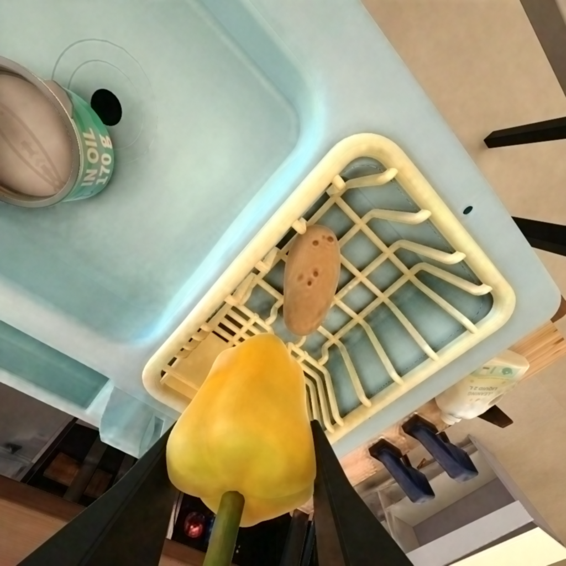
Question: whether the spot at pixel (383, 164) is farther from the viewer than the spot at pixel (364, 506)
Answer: yep

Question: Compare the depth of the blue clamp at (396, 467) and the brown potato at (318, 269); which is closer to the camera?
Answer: brown potato

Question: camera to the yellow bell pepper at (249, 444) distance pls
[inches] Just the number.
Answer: 2.9

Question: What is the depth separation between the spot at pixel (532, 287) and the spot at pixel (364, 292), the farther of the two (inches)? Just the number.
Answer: 2.3

